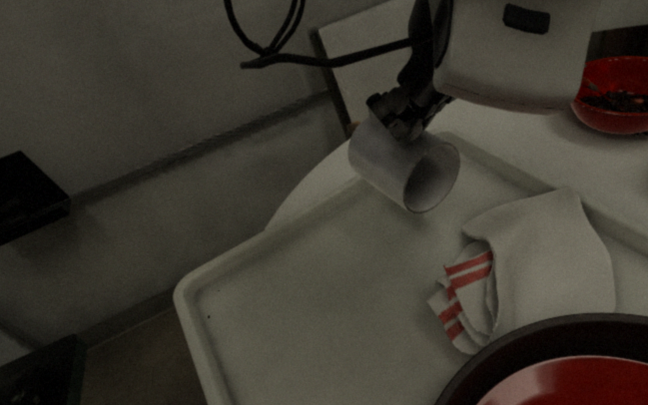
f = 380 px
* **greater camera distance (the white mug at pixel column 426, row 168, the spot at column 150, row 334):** The spot at column 150, row 334
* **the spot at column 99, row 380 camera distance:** 1.3 meters
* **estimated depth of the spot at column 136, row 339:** 1.4 meters
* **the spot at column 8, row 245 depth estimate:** 1.1 meters
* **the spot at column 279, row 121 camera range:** 1.2 meters
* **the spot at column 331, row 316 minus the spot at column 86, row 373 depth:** -0.9 meters
